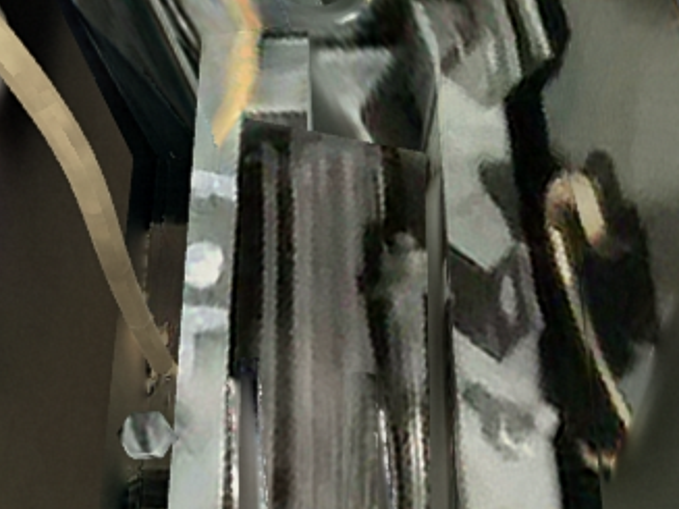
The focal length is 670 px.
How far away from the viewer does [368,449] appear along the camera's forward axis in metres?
0.226

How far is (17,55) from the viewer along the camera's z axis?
19.6 centimetres

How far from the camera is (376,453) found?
22.8cm

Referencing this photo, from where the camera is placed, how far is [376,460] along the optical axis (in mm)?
227

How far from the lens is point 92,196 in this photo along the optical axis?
0.730 feet

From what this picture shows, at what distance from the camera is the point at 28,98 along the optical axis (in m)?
0.199
